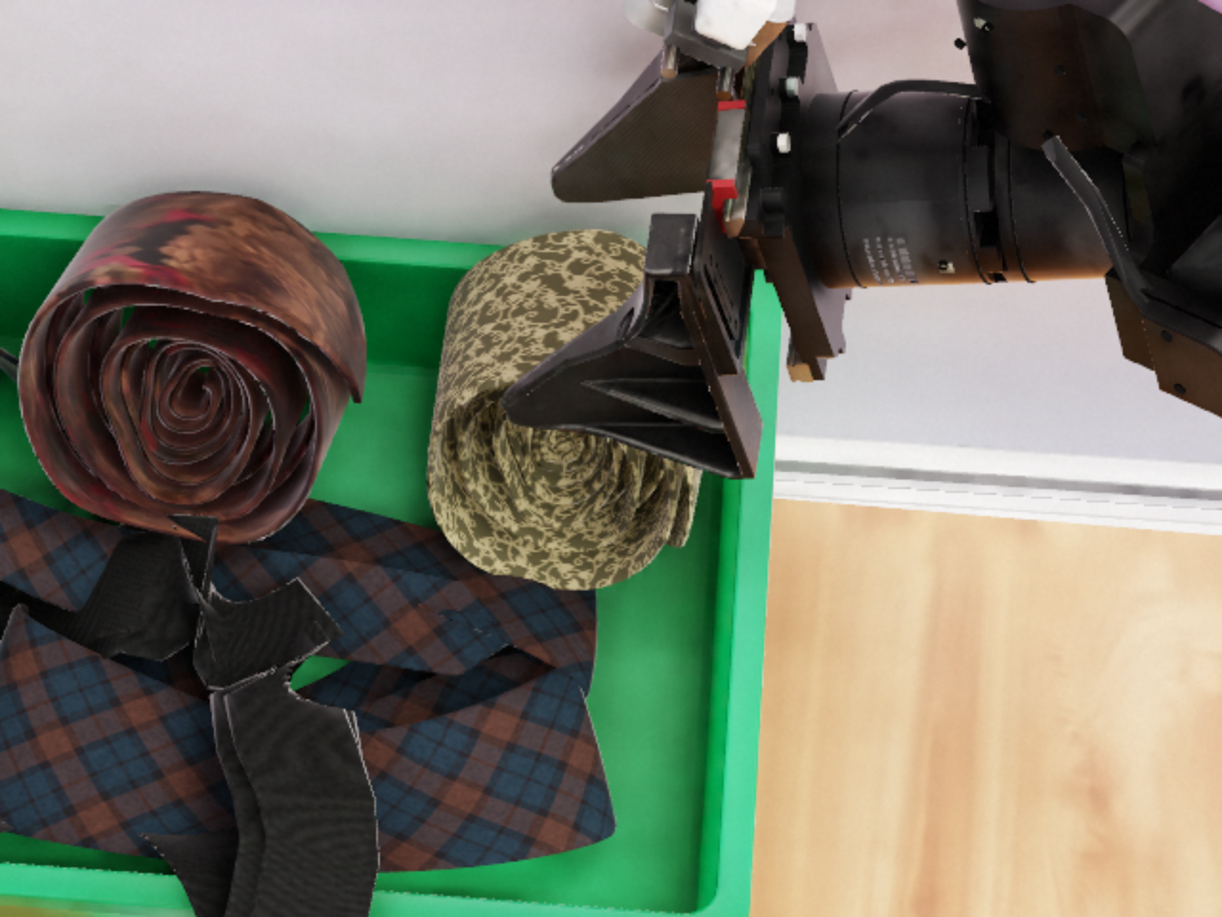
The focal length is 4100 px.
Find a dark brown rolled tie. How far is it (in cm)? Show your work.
Position in the image: (117, 425)
Edge pixels: (107, 518), (282, 211)
Span in pixels = √((282 − 107)² + (518 − 211)²) = 353 px
Physical span ≈ 11.7 cm
Distance = focal length × physical span / span in pixels = 4100 × 11.7 / 353 = 135.9 cm
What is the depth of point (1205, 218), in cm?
113.5
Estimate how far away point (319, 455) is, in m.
1.322
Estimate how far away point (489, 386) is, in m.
1.319
